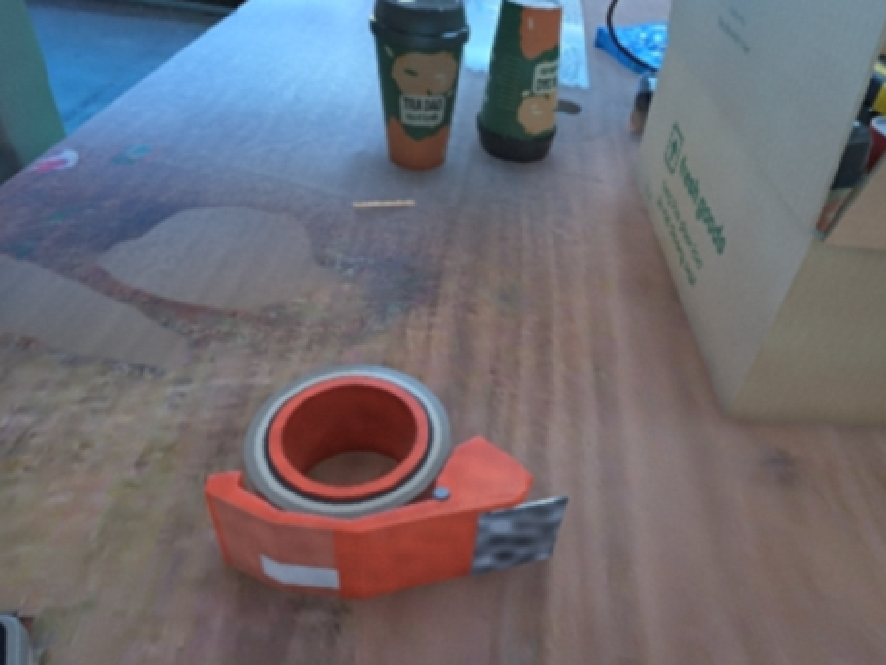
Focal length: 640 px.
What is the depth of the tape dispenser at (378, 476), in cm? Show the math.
Physical size ≈ 12.5 cm
Edges: (209, 513), (502, 449)
Size in the image = √((502 - 209)² + (513 - 449)²) = 300 px
Distance = focal length × physical size / size in the image = 640 × 12.5 / 300 = 26.7 cm
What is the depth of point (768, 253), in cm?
36.9
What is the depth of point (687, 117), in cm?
52.1
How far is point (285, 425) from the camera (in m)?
0.295
